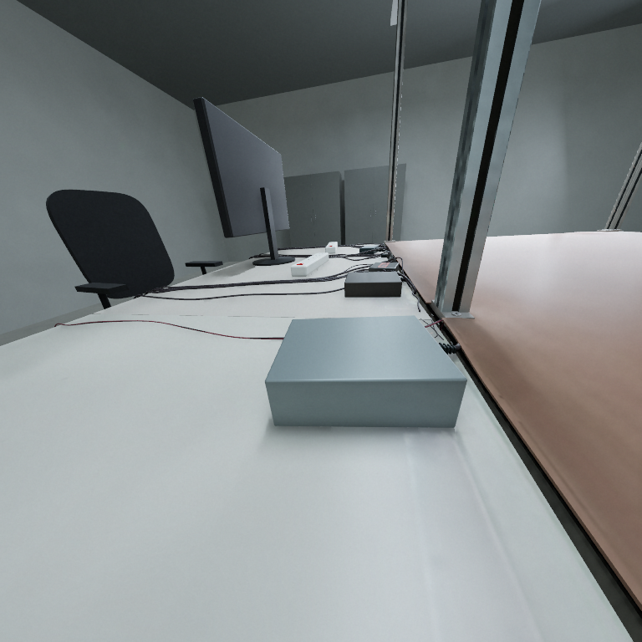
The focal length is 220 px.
1. Say which is more distant from the camera: the spot at pixel <219, 290> or the power supply at <326, 392>.
[a] the spot at pixel <219, 290>
[b] the power supply at <326, 392>
a
2. Say which is more distant from the camera: the power strip at <304, 271> or the black box at <373, 286>.
[a] the black box
[b] the power strip
b
3. Say which is more distant from the camera: the spot at pixel <340, 586> or the spot at pixel <620, 345>.
[a] the spot at pixel <340, 586>
[b] the spot at pixel <620, 345>
b
4. Say which is more distant from the camera: the spot at pixel <221, 292> or the spot at pixel <104, 539>.
[a] the spot at pixel <221, 292>
[b] the spot at pixel <104, 539>
a
5. Say which is more distant from the camera: the spot at pixel <563, 608> or the spot at pixel <233, 229>.
[a] the spot at pixel <563, 608>
[b] the spot at pixel <233, 229>
b
6. Using depth, how far is the black box at <373, 286> from the spot at pixel <340, 586>?
[a] 42.8 centimeters
[b] 70.9 centimeters
a
